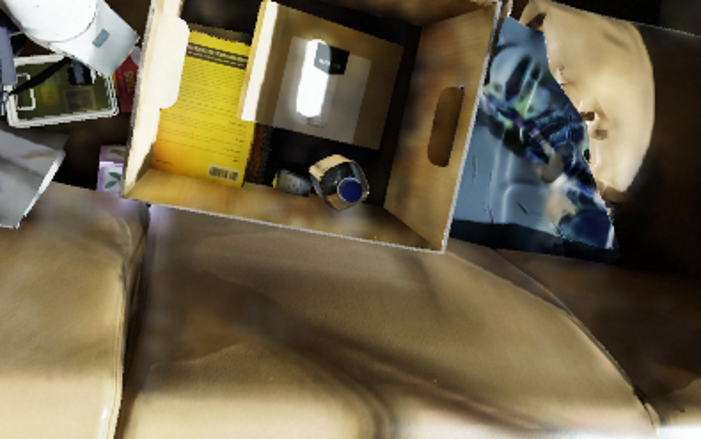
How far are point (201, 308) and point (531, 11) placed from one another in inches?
32.08

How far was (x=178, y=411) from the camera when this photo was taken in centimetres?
47.8

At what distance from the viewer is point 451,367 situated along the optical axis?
599 millimetres

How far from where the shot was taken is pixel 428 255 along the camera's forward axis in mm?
792

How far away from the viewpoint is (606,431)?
63.3 cm

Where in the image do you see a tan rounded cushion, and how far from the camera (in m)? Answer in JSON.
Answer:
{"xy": [645, 100], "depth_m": 1.072}

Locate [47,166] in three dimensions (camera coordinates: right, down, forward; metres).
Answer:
(-0.371, -0.066, 0.662)

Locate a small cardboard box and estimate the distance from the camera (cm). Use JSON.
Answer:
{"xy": [332, 82], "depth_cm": 77.7}

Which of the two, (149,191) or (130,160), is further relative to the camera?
(149,191)

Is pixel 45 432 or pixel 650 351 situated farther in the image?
pixel 650 351

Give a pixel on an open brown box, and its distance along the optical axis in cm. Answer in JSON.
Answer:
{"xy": [417, 153], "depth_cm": 81.7}

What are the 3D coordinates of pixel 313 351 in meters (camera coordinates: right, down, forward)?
(-0.037, 0.126, 0.555)

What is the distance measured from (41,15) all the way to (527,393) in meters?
0.609

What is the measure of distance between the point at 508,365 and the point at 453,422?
0.350 feet

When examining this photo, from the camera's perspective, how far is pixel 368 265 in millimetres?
710

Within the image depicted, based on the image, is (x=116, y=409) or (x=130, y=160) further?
(x=130, y=160)

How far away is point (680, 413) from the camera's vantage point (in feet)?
2.239

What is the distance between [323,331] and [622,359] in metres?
0.418

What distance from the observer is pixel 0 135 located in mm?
696

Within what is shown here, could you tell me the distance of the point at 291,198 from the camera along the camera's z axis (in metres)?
0.825
